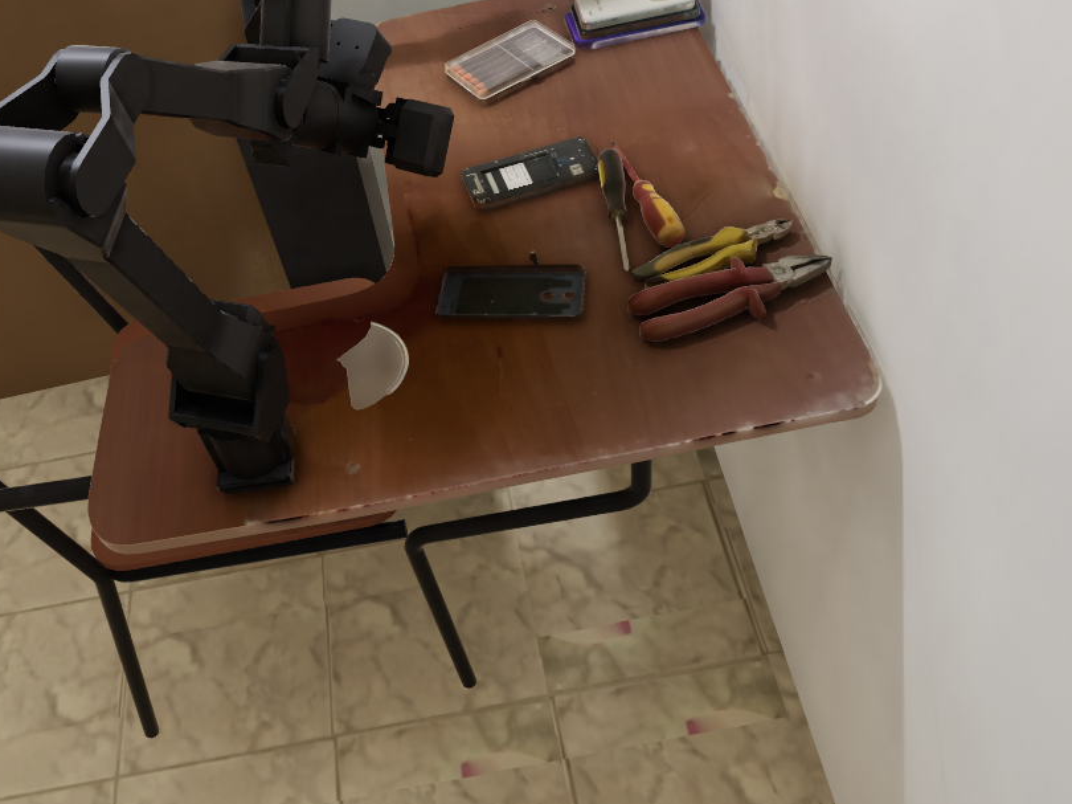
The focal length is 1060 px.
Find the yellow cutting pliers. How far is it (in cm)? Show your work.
Location: (744, 251)
Endpoints: (631, 273), (790, 230)
Apparent span = sqrt((790 - 631)^2 + (273 - 230)^2) = 165 px
Physical span ≈ 15.8 cm
Depth = focal length * physical span / apparent span = 1060 * 15.8 / 165 = 101.5 cm
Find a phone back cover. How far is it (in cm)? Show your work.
Location: (462, 292)
Endpoints: (439, 291), (583, 291)
Apparent span = 583 - 439 = 144 px
Physical span ≈ 14.1 cm
Depth = focal length * physical span / apparent span = 1060 * 14.1 / 144 = 103.8 cm
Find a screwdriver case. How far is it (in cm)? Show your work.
Location: (510, 64)
Endpoints: (458, 87), (561, 35)
Apparent span = sqrt((561 - 458)^2 + (87 - 35)^2) = 115 px
Physical span ≈ 14.0 cm
Depth = focal length * physical span / apparent span = 1060 * 14.0 / 115 = 129.0 cm
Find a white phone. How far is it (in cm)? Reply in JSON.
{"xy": [601, 8], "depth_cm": 125.3}
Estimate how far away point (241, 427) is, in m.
0.847
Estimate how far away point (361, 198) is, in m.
1.398
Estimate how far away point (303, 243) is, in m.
1.451
